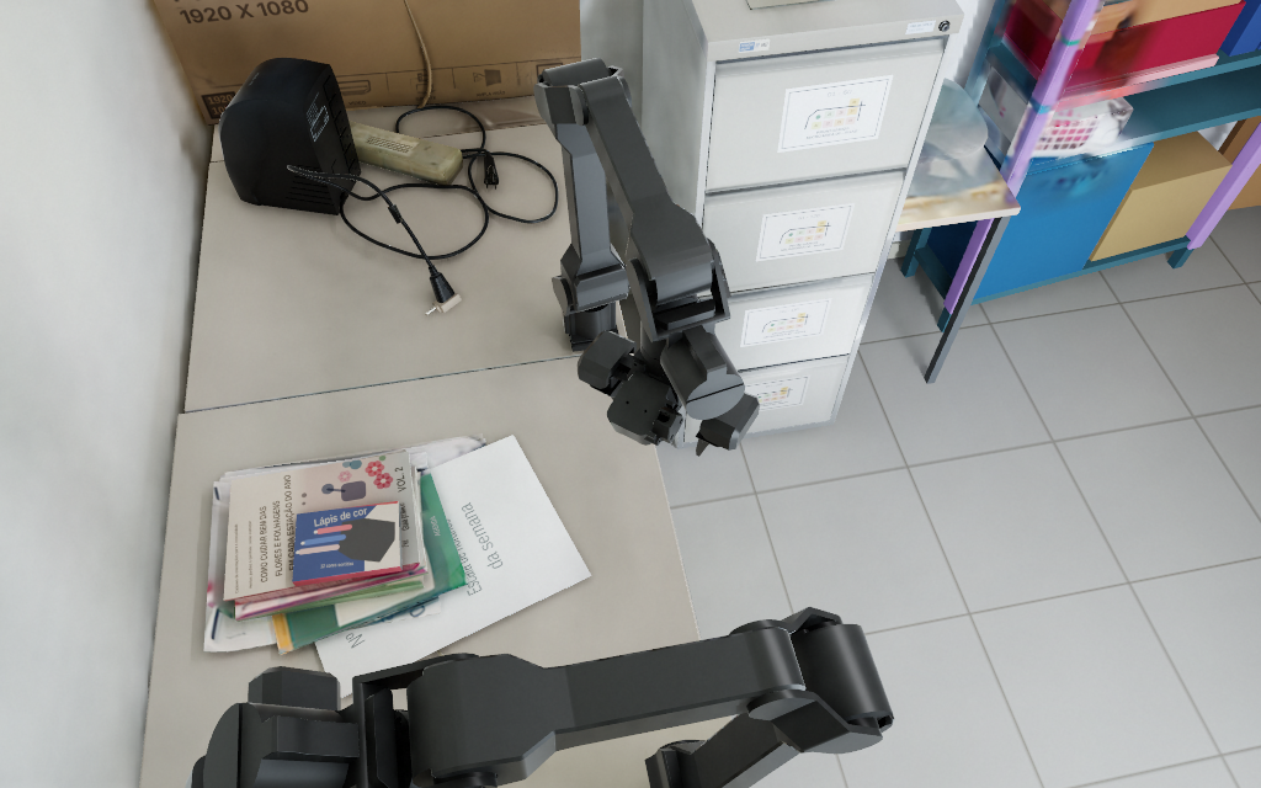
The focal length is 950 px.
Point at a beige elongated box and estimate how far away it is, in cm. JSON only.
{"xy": [442, 169], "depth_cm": 140.7}
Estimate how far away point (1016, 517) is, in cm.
261.5
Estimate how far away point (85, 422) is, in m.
0.959
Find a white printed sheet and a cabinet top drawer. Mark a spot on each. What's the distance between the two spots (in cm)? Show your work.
White printed sheet: at (519, 544), depth ≈ 108.9 cm
Cabinet top drawer: at (844, 86), depth ≈ 177.7 cm
Offset across the image ≈ 91.9 cm
Depth offset = 177.7 − 108.9 = 68.8 cm
Total distance = √(offset across the image² + depth offset²) = √(91.9² + 68.8²) = 114.8 cm
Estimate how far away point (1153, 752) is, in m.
2.256
